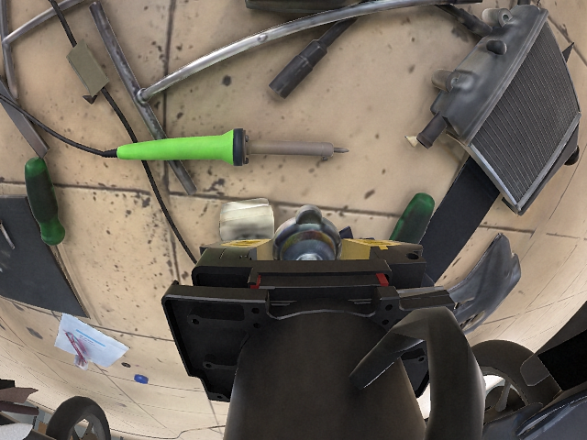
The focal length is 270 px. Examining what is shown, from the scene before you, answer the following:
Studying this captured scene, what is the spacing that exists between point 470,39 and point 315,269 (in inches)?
10.02

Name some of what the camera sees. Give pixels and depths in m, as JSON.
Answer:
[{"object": "parts bag", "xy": [66, 340], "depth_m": 0.388}, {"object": "black cord", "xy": [88, 68], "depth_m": 0.146}, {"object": "green handled screwdriver", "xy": [36, 187], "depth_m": 0.178}, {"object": "grey radiator", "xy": [492, 103], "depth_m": 0.164}, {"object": "green soldering iron", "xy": [228, 152], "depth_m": 0.191}]

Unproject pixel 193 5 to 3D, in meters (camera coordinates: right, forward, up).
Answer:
(-0.075, 0.143, 0.160)

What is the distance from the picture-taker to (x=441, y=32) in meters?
0.167

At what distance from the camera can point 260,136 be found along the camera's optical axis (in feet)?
0.707

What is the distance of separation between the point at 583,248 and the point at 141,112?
1.012m

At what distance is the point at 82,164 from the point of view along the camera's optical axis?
0.204 m

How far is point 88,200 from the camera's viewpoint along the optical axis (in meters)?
0.227

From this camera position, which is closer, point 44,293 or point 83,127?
point 83,127

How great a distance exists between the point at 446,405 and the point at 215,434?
1635 mm

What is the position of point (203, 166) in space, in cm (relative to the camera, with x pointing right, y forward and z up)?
(-8.0, 22.5, 4.8)

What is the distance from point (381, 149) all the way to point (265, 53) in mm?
133

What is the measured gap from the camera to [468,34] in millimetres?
166

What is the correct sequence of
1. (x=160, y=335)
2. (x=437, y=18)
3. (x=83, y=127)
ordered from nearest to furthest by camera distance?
(x=437, y=18) → (x=83, y=127) → (x=160, y=335)

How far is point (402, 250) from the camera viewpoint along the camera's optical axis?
0.109 meters

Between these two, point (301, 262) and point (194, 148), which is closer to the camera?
point (301, 262)

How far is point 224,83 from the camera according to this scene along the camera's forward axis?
18.6 cm

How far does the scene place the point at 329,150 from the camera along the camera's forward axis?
209 millimetres
